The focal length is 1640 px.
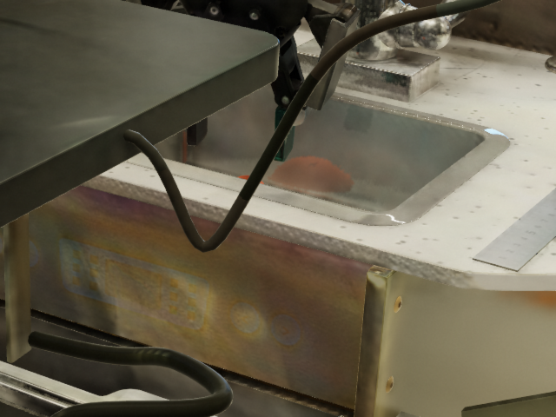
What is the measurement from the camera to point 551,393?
0.884 metres

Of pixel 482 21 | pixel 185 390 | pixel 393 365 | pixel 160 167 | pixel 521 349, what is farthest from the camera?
pixel 482 21

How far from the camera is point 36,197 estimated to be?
556mm

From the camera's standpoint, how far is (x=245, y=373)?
92.0 cm

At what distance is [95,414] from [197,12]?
0.582m

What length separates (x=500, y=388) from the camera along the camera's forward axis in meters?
1.080

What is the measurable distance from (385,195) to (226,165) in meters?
0.117

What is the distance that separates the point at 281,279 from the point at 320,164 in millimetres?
200

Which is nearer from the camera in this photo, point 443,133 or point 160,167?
point 160,167

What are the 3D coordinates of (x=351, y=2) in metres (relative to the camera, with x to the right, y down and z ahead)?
(0.048, -0.134, 1.071)

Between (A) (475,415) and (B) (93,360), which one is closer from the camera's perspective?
(B) (93,360)

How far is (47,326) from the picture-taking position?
0.979 meters

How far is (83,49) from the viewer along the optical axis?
670 millimetres

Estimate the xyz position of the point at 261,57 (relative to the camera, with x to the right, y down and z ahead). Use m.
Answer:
(-0.007, -0.062, 0.681)

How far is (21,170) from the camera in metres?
0.547

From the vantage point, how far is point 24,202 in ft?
1.808

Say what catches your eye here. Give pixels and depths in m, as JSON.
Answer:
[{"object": "metal ruler", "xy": [509, 241], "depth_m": 0.864}]

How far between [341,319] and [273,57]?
0.742 ft
